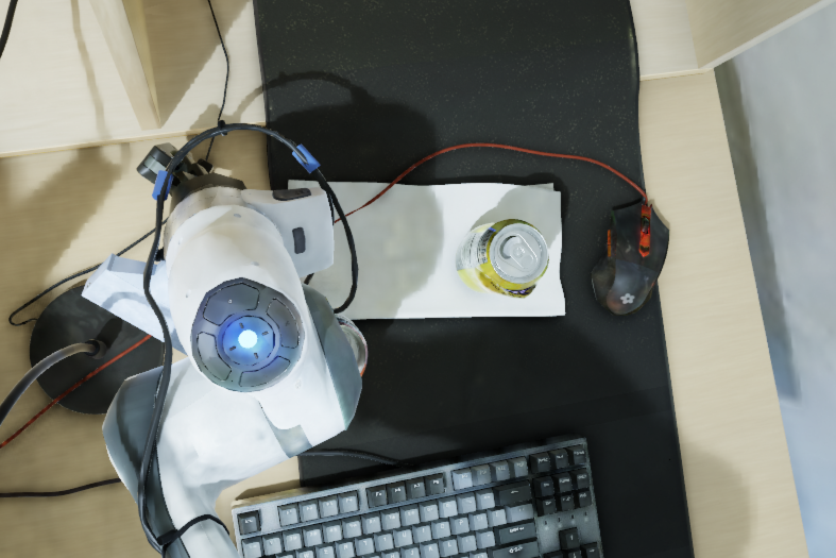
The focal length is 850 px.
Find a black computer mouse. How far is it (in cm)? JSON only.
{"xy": [627, 296], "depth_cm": 87.2}
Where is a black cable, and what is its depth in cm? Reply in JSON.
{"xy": [92, 486], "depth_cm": 79.7}
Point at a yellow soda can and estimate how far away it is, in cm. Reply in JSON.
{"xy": [504, 268], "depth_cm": 76.1}
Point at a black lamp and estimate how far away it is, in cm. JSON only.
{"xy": [82, 340], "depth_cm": 79.2}
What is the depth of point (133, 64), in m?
0.625
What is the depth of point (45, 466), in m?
0.796
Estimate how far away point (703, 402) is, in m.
0.912
